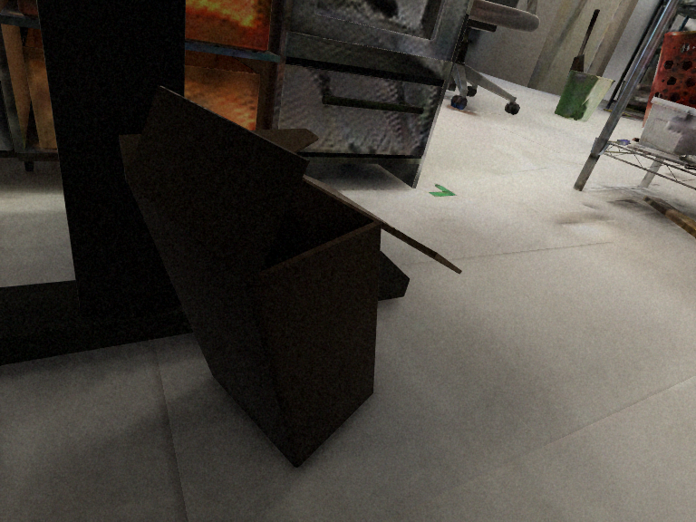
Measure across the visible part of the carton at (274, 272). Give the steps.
True size ≈ 23.9 cm
Edges: (127, 134), (374, 365)
Size in pixels = √((374 − 127)² + (365 − 134)²) = 338 px
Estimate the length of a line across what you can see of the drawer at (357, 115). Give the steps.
True size ≈ 13.5 cm
Edges: (352, 153), (363, 74)
Size in pixels = √((363 − 352)² + (153 − 74)²) = 80 px
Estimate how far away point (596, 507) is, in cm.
34.1
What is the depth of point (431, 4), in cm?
72.0
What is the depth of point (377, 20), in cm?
69.2
